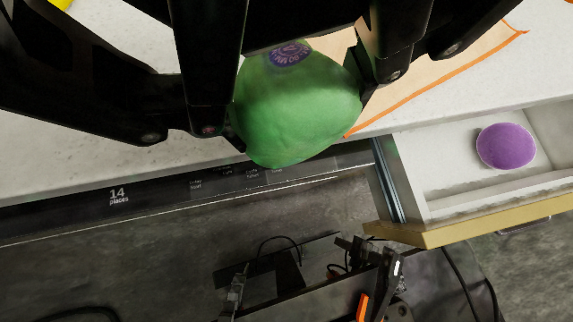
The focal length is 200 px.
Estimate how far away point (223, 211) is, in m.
1.002
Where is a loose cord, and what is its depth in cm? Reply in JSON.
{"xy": [461, 282], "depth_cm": 26.8}
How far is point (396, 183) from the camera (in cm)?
29.4
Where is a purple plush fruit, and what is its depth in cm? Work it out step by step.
Location: (507, 146)
Edges: (506, 121), (506, 169)
Apparent span = 169 - 121 = 48 px
Real span ≈ 8.6 cm
Distance from the camera = focal length × real span / apparent span = 200 × 8.6 / 48 = 35.8 cm
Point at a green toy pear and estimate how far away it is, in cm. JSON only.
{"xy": [307, 91], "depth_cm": 8.1}
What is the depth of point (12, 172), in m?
0.168
